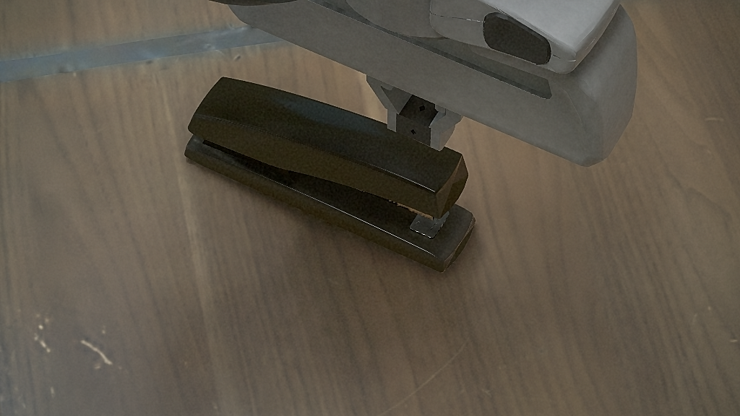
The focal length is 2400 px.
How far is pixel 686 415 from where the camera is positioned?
1.18 meters

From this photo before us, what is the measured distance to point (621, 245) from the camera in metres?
1.25

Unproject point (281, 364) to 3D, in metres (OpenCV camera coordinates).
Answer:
(-0.044, 0.078, 1.199)

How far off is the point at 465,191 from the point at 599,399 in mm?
143

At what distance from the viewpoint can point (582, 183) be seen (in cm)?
126.8

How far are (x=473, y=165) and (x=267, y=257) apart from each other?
0.12m

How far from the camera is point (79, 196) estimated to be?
1.26 m

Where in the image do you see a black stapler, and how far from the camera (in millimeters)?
[373, 187], 1210 millimeters

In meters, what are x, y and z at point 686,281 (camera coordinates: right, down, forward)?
(0.163, 0.038, 1.232)

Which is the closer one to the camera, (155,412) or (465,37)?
(465,37)

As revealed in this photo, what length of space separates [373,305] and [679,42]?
24.5cm

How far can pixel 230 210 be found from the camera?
125.5 centimetres

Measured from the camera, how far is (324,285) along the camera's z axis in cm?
122.7

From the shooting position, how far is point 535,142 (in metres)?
1.10

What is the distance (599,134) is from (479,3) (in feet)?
0.30

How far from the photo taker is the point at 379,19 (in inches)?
41.24

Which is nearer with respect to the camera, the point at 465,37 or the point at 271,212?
the point at 465,37
